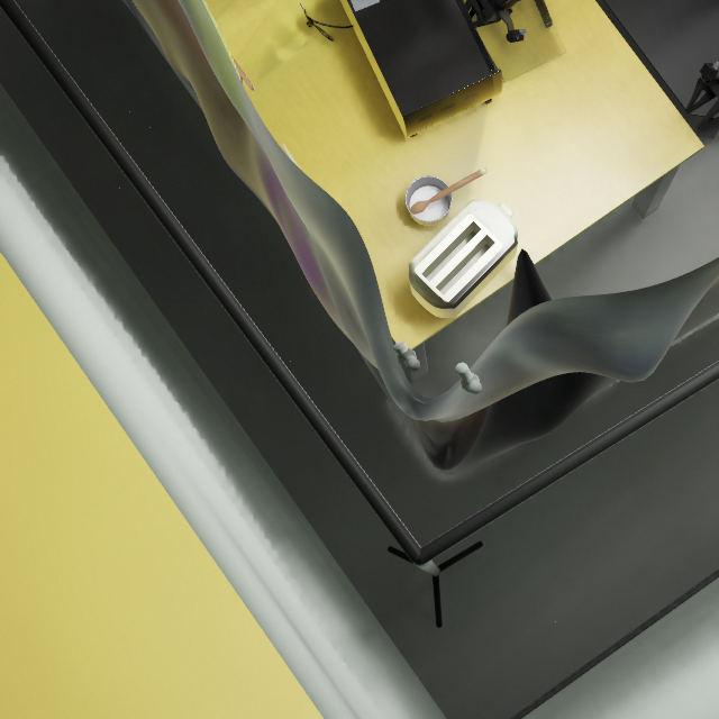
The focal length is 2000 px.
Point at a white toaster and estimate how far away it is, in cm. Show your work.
Pixel: (445, 271)
Edge pixels: (419, 302), (512, 209)
Apparent size = √((512 - 419)² + (302 - 209)²) = 132 px
Physical size ≈ 27.8 cm
Distance = focal length · physical size / apparent size = 2000 · 27.8 / 132 = 421.2 cm
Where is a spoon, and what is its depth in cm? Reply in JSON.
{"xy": [420, 208], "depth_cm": 434.5}
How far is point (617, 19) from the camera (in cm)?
492.3
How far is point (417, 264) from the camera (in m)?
4.195
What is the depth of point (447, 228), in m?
4.200
